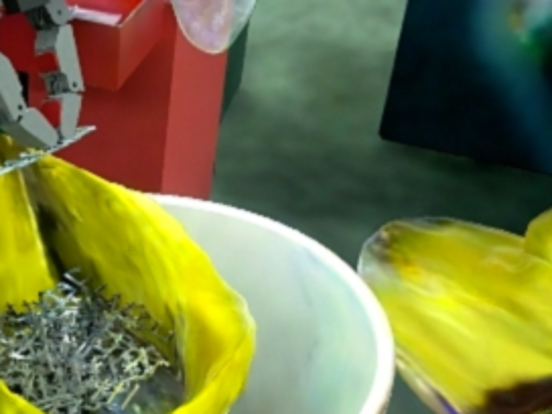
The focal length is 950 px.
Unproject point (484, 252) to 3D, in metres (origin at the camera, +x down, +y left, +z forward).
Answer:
(0.065, -0.305, 1.476)

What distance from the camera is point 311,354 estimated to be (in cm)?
131.3

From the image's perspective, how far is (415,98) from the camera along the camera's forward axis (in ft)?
8.214

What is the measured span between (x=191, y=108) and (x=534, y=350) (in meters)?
0.625

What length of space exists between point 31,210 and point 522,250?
734 millimetres

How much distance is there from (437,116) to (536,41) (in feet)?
1.008

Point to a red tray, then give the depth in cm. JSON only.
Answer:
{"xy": [124, 41], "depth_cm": 115.5}

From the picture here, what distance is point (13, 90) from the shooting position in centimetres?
91.6

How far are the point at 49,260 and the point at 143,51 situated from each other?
0.992ft

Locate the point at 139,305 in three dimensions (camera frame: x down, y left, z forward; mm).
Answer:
(120, 168, 1165)

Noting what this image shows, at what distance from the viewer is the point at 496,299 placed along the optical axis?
1412 mm

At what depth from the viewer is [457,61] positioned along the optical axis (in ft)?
7.976

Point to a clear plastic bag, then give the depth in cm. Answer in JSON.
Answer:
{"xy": [222, 7], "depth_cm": 120.3}

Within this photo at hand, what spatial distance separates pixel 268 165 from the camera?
2.401 meters

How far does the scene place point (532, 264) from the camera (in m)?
1.435

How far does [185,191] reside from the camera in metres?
1.665
